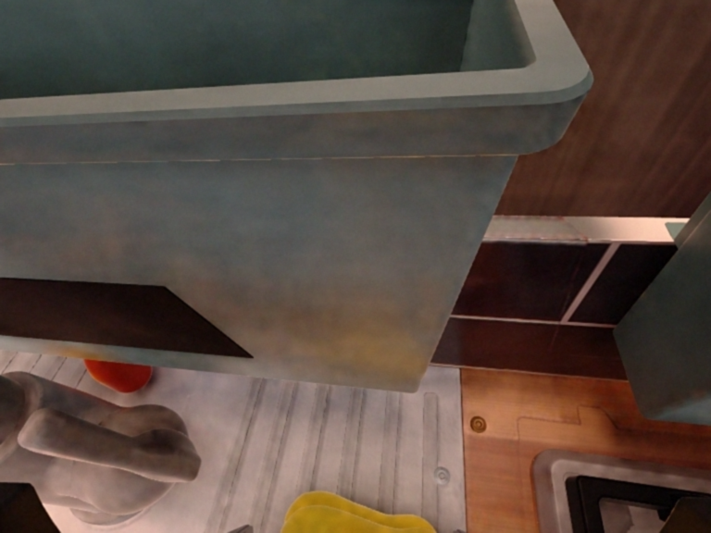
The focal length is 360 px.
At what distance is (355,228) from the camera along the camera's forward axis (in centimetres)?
4.5

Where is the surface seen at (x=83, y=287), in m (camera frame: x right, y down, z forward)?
(-0.057, 0.004, 0.075)

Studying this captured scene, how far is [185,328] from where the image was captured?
9.2 centimetres

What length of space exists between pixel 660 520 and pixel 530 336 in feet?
0.25

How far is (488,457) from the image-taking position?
0.16 meters

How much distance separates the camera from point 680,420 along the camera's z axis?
0.364 ft

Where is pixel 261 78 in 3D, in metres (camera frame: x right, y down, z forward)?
(-0.019, -0.038, 0.073)

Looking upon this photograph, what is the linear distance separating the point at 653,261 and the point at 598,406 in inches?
3.55

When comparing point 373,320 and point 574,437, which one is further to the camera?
point 574,437

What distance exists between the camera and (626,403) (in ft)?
0.53

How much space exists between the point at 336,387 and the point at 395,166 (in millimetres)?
165

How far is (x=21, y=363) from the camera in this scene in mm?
214

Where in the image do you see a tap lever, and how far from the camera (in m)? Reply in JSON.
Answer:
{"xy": [104, 454], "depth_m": 0.099}

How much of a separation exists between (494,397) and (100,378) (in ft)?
0.63

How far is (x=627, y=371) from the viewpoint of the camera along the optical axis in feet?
0.40

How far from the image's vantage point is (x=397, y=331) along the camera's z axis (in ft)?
0.25

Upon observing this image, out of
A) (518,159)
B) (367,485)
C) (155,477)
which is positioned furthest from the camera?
(518,159)

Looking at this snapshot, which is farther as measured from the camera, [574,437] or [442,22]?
[574,437]
